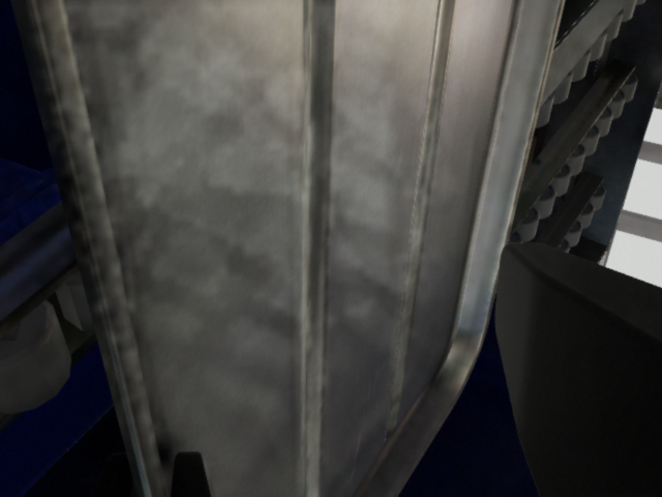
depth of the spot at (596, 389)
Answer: Looks like 66 millimetres.
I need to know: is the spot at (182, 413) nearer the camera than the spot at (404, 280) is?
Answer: Yep.
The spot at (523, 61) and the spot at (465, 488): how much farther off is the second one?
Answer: I'd say 238 millimetres.
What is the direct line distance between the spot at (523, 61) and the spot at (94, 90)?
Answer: ~146 millimetres
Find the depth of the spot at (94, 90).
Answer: It's 84 millimetres away.
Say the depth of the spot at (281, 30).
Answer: 111 millimetres.
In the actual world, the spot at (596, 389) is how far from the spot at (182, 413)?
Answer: ~77 millimetres
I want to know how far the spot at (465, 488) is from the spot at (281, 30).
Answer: About 378 millimetres.
